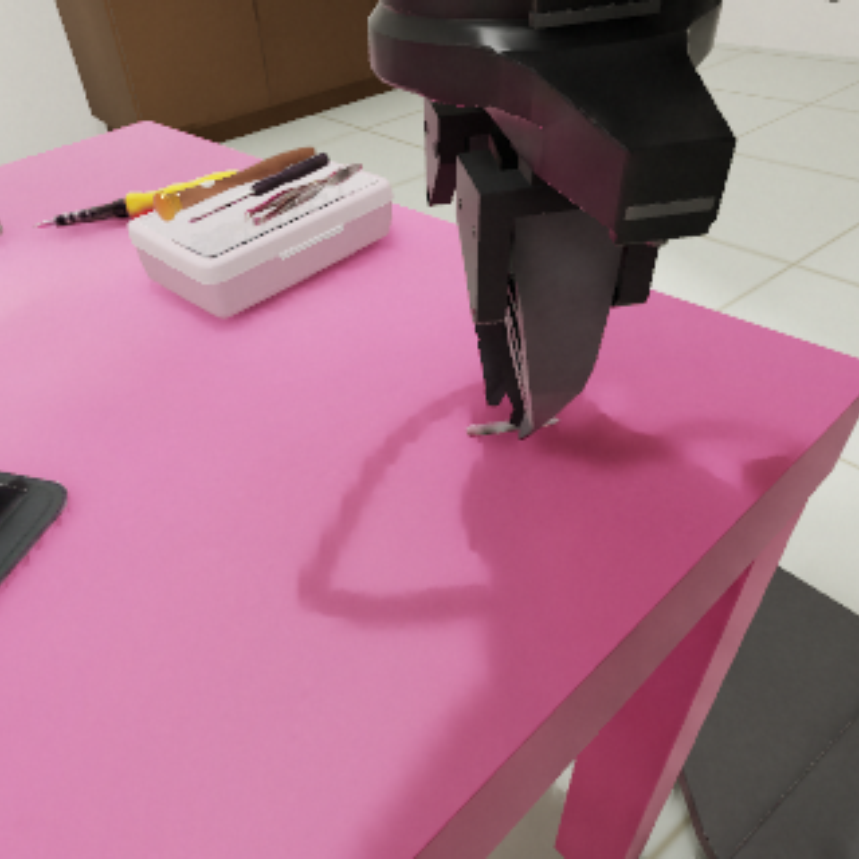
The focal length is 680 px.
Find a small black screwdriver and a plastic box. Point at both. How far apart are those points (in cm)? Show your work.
Small black screwdriver: at (291, 175), depth ≈ 33.7 cm
Plastic box: at (165, 259), depth ≈ 30.7 cm
Gap in the image plane ≈ 7.3 cm
Depth gap = 33.7 − 30.7 = 3.0 cm
Total distance = √(gap in the image plane² + depth gap²) = √(7.3² + 3.0²) = 7.9 cm
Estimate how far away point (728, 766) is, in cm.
51.8
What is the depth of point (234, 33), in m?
1.860
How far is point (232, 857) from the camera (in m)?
0.138
